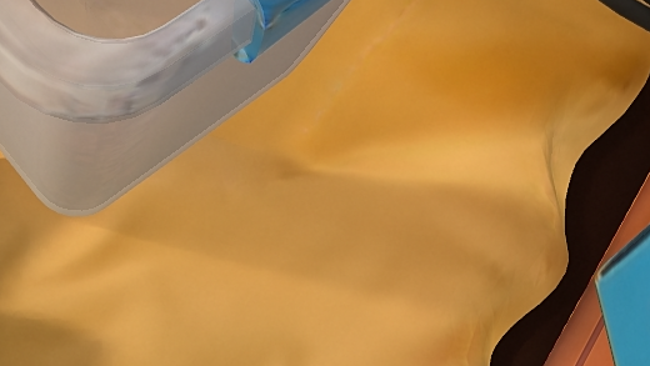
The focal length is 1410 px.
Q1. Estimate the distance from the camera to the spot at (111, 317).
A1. approximately 437 mm

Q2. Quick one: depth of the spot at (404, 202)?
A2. approximately 472 mm

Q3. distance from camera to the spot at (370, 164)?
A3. approximately 476 mm

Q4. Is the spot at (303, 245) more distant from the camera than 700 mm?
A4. no

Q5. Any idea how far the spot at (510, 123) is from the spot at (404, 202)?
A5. approximately 51 mm

